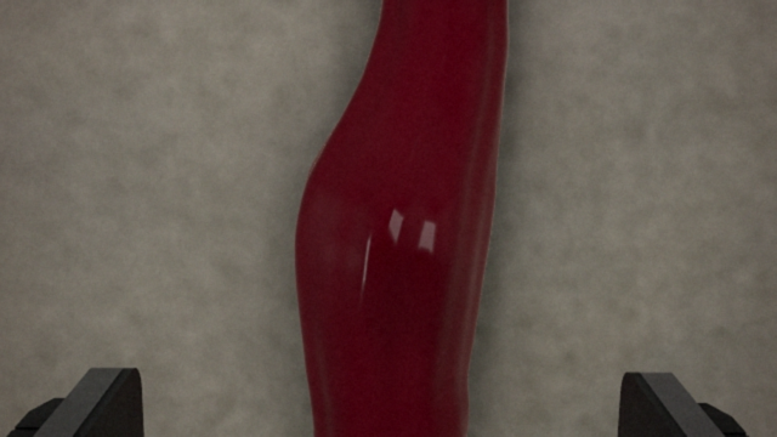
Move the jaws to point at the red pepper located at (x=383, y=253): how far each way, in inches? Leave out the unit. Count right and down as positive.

(0.0, -0.7)

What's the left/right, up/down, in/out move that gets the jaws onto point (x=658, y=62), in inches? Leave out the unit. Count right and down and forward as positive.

(2.5, -2.1, 2.8)

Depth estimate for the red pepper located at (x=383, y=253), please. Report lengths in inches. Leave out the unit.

7.3

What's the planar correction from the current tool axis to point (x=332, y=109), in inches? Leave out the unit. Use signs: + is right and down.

(-0.5, -1.7)

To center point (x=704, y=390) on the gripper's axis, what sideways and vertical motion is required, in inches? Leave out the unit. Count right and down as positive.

(3.1, 1.0)

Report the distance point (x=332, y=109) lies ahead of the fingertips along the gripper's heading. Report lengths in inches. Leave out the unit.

3.1

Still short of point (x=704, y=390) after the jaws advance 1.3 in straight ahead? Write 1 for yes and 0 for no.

1

